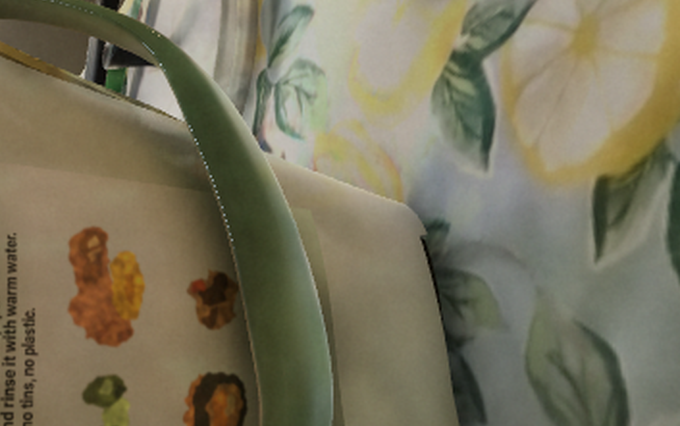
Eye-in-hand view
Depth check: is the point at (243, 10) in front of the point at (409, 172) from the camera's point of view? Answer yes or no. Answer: No.
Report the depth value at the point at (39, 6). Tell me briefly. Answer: Roughly 235 mm.
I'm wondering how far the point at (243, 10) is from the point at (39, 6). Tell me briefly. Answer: Somewhere around 192 mm.
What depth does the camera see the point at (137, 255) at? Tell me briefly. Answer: Somewhere near 207 mm.
